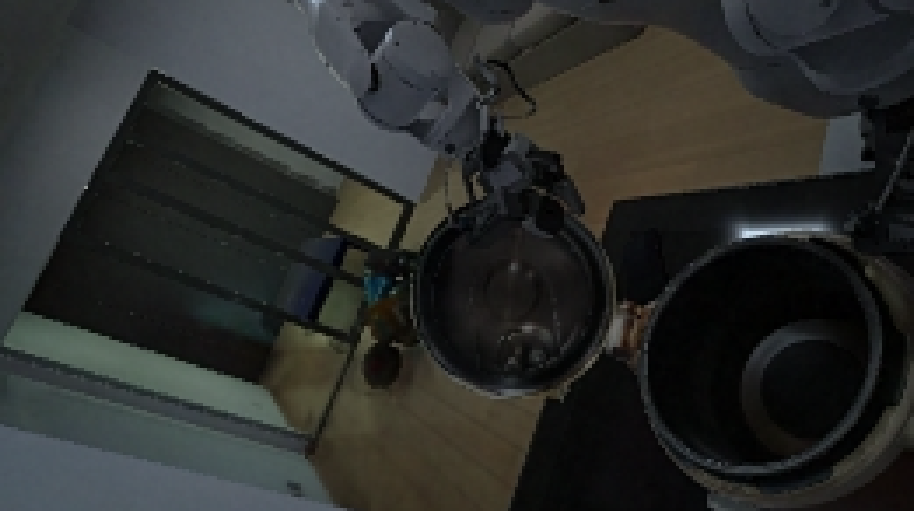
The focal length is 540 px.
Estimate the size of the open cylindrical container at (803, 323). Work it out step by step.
Actual size ≈ 23.4 cm
Edges: (672, 444), (850, 266)
Size in pixels = √((850 - 672)² + (444 - 266)²) = 252 px
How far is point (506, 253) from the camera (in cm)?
76.0
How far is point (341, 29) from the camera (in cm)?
57.0
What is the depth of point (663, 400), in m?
0.60
